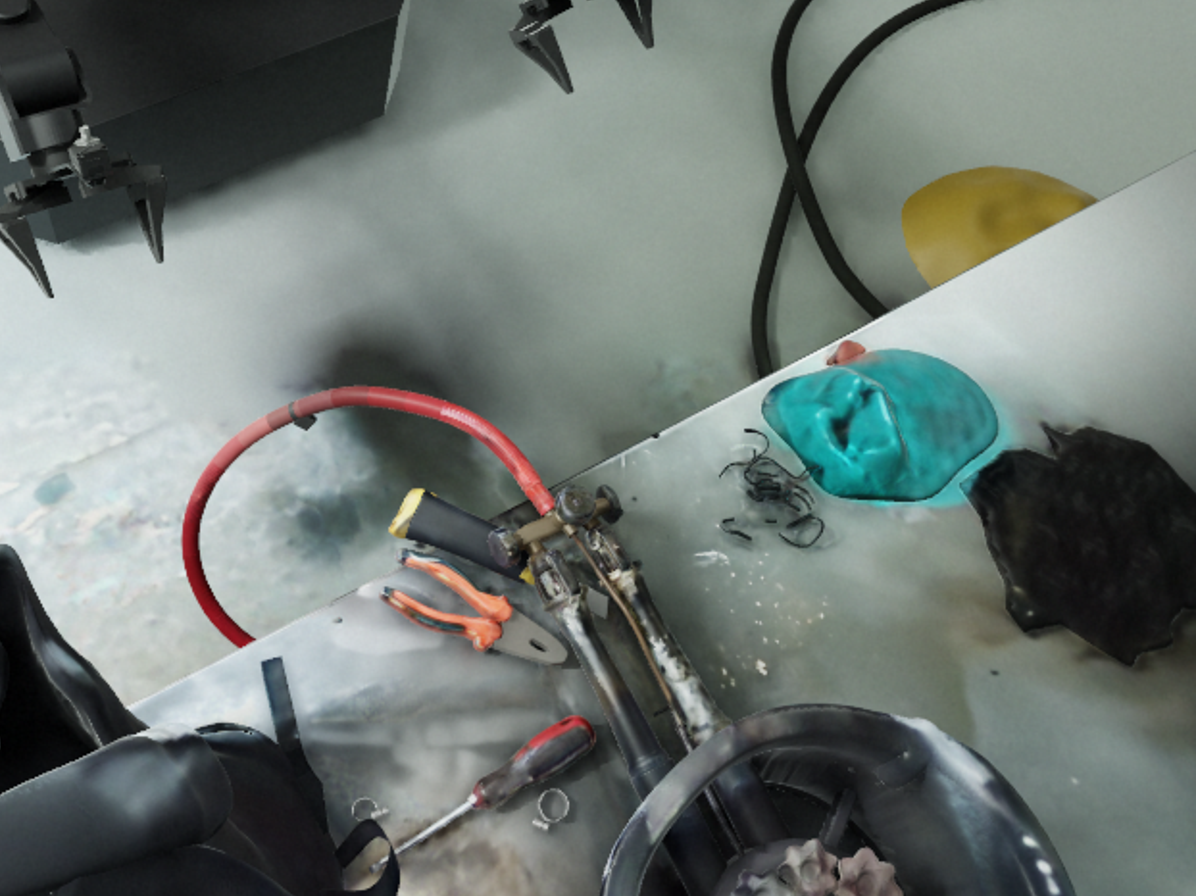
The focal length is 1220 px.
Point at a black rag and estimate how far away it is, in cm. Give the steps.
Position in the image: (1068, 566)
Opposite edges: (1035, 450), (1171, 647)
Span in pixels = √((1171 − 1035)² + (647 − 450)²) = 239 px
Physical span ≈ 21.5 cm
Depth = focal length × physical span / span in pixels = 1220 × 21.5 / 239 = 109.7 cm
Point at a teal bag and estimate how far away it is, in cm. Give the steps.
Position in the image: (916, 416)
Opposite edges: (839, 363), (942, 488)
Span in pixels = √((942 − 839)² + (488 − 363)²) = 162 px
Physical span ≈ 15.2 cm
Depth = focal length × physical span / span in pixels = 1220 × 15.2 / 162 = 114.5 cm
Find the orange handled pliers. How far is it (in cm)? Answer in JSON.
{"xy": [497, 616], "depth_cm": 101.5}
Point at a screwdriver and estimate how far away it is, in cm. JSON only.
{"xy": [533, 768], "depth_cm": 96.6}
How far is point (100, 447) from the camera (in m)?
1.497
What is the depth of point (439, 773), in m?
0.976
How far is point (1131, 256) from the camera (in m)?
1.319
